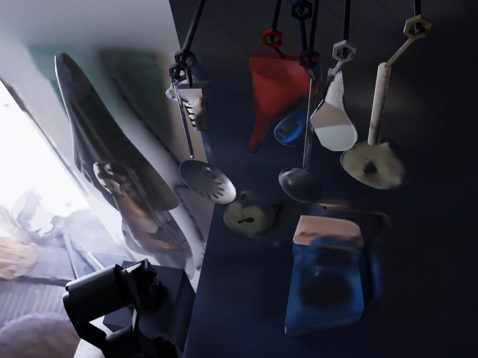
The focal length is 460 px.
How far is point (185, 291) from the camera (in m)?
1.024
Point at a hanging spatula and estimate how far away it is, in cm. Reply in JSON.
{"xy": [331, 124], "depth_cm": 60.4}
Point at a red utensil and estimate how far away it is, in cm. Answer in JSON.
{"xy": [276, 96], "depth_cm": 64.5}
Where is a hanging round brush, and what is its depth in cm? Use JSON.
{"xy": [369, 165], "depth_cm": 66.2}
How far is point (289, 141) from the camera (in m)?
0.738
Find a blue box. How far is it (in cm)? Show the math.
Location: (314, 306)
Edge pixels: (323, 329), (329, 251)
Size in pixels = √((329 - 323)² + (329 - 251)²) = 78 px
Real size ≈ 15.7 cm
Distance = focal length · real size / size in pixels = 460 · 15.7 / 78 = 92.6 cm
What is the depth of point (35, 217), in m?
2.044
